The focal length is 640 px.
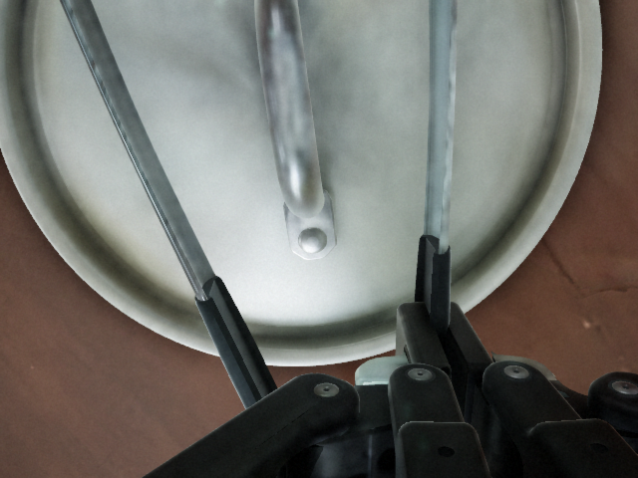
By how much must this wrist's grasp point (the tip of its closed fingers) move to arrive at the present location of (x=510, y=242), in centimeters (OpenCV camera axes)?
(3.8, -2.4, 4.9)

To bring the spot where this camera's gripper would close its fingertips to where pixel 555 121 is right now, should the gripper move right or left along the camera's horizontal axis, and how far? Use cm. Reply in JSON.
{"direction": "right", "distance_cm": 5.0}

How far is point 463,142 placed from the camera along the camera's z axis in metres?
0.204

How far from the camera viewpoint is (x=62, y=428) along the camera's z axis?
247 mm

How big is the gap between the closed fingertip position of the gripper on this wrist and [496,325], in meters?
0.077

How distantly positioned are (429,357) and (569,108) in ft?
0.369

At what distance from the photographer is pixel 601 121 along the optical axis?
0.212 m

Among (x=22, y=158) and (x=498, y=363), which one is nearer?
(x=498, y=363)

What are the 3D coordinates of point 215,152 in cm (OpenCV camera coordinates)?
(-3.2, -2.7, 20.0)

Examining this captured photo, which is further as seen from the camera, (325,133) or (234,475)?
(325,133)

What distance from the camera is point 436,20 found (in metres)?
0.143

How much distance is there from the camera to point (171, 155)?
202 millimetres

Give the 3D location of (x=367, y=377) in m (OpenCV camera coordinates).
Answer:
(0.010, 0.029, 0.131)

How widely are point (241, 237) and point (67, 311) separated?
0.243 feet

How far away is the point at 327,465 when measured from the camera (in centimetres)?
11.3

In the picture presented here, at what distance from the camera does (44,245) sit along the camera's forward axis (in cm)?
22.4

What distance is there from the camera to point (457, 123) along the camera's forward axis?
0.201 meters

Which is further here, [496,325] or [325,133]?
[496,325]

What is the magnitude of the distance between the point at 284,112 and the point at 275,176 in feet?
0.165

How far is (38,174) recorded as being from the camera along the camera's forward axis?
0.691 ft

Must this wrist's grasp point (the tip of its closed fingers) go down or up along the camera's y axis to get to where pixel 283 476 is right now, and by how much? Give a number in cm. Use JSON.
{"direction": "down", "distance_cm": 1.8}

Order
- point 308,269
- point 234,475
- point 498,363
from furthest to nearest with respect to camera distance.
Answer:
point 308,269 → point 498,363 → point 234,475

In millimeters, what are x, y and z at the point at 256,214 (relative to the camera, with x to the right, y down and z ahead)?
(-20, -8, 208)

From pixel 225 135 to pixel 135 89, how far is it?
0.103 ft

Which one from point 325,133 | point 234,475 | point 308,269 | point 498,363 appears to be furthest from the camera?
point 308,269

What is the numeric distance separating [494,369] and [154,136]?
0.426ft

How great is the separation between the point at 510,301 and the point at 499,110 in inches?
2.79
